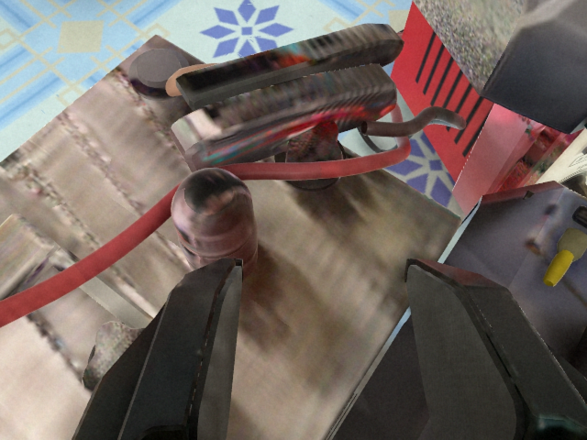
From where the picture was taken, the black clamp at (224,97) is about 14.7cm away.
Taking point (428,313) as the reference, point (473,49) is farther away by 14.7cm.
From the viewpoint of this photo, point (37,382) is 13.2cm away.
